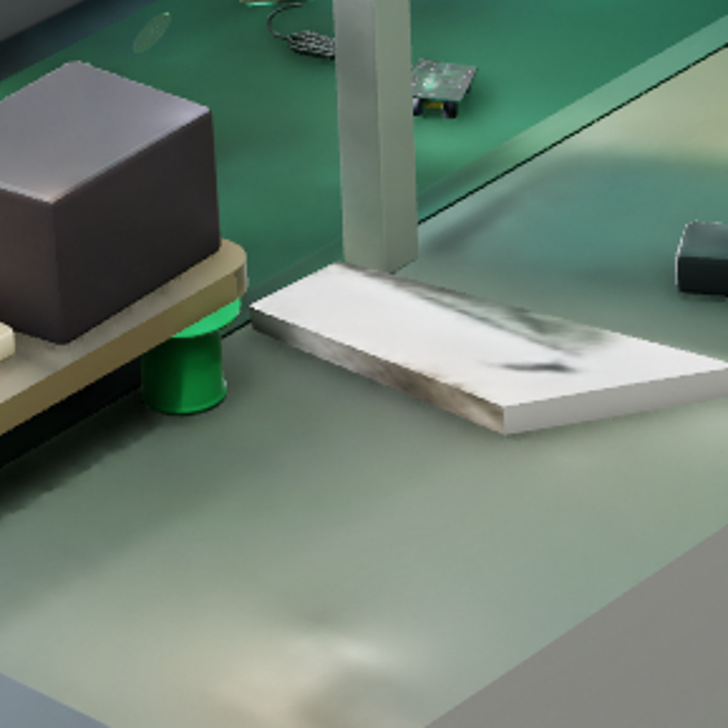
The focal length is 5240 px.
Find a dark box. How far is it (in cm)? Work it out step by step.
Position in the image: (102, 170)
Endpoints: (2, 98), (123, 309)
Size in pixels = √((123 - 2)² + (309 - 98)²) = 243 px
True size ≈ 15.3 cm
Depth = focal length · true size / size in pixels = 5240 · 15.3 / 243 = 329.9 cm
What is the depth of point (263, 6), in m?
3.717
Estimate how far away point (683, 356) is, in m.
3.190
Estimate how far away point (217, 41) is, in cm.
367.2
